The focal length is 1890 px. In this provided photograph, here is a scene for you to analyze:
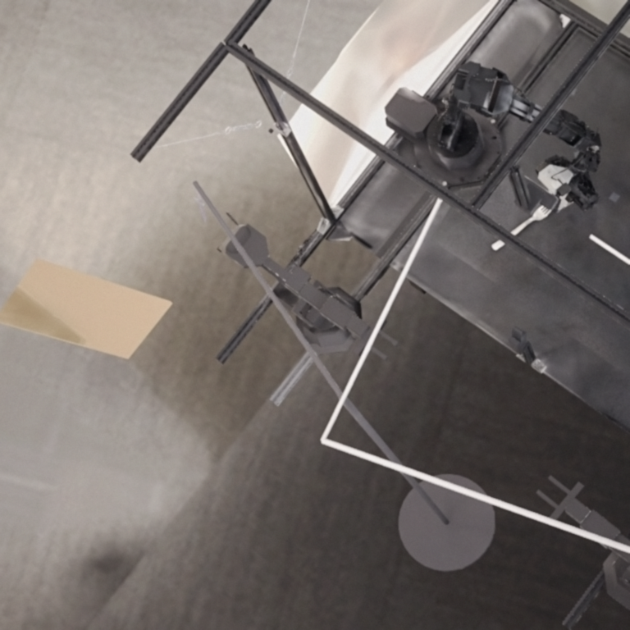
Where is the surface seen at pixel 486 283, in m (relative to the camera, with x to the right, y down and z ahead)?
(0.403, -0.074, 4.437)

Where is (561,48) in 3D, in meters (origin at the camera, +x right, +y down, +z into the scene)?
(0.594, -0.642, 4.561)

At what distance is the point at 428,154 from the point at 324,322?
0.489m

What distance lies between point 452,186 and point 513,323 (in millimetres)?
365

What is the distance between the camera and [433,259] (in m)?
4.481

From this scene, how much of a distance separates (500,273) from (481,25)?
62.8 centimetres

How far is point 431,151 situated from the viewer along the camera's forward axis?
4.465 meters

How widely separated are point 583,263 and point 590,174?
0.221 metres

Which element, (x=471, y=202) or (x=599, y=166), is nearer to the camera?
(x=471, y=202)

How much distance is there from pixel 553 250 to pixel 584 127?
338 mm

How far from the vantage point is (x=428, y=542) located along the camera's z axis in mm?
5032

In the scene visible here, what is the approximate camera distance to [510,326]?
4.396m

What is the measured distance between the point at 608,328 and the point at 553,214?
30.8 cm

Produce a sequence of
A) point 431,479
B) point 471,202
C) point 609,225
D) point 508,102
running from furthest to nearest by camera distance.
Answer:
point 609,225 > point 508,102 > point 431,479 > point 471,202

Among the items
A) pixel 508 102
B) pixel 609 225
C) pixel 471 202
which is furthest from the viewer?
pixel 609 225

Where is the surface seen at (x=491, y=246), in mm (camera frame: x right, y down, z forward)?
(417, -161, 4460)

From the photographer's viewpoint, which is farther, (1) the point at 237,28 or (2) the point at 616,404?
(2) the point at 616,404

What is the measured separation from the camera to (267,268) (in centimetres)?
432.3

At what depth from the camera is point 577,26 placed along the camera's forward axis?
14.957ft

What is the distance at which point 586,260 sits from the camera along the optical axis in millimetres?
4401

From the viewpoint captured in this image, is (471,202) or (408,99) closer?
(471,202)

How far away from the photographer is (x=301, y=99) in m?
3.520

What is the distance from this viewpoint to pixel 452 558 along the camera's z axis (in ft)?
16.429
